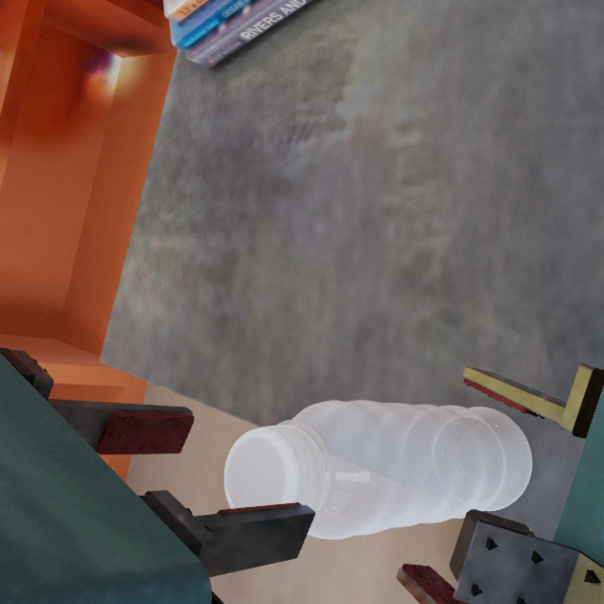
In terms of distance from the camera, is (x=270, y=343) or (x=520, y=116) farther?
(x=270, y=343)

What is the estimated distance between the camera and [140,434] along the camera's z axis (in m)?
0.283

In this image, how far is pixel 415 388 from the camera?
18.65 inches

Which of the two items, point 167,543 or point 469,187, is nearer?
point 167,543

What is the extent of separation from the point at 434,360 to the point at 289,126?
0.232 metres

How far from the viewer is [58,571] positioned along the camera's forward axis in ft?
0.484

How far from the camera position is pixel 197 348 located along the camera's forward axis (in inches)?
24.20

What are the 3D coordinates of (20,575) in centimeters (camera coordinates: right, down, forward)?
(-5.3, 5.1, 14.2)

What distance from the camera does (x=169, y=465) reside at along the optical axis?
173.5 cm

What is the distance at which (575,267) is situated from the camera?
0.417 m

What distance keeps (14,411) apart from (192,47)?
0.497 metres

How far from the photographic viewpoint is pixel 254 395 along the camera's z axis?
1.851ft

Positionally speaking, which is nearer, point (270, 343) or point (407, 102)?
point (407, 102)

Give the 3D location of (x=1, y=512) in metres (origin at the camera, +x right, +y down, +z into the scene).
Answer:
(-0.064, 0.045, 0.159)

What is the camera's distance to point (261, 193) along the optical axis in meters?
0.592

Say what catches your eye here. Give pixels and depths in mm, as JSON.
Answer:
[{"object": "translucent water bottle", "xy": [403, 488], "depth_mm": 315}]

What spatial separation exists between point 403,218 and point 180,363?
24.0cm

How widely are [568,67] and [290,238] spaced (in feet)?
0.760
